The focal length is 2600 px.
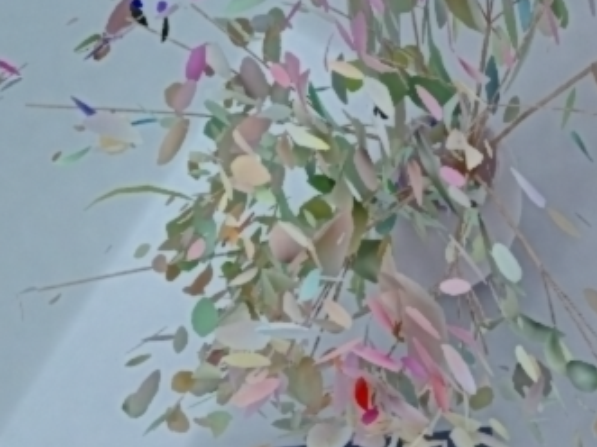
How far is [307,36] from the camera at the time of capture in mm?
1141

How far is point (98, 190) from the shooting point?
112.8 centimetres

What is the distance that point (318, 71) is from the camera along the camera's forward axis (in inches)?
44.76

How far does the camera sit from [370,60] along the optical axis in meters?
0.817

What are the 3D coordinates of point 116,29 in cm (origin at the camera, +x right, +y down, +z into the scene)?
(-6.3, -6.7, 89.9)

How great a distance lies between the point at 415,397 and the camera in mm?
910

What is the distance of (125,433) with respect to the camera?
1.104 m

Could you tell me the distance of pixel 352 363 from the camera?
0.827m

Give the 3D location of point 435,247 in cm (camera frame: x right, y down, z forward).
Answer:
(5.4, 1.0, 102.4)

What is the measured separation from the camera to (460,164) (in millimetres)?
1016

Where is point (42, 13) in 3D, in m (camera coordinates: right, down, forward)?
(-0.113, -0.093, 1.147)

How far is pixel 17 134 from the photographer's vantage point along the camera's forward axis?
113.5 cm
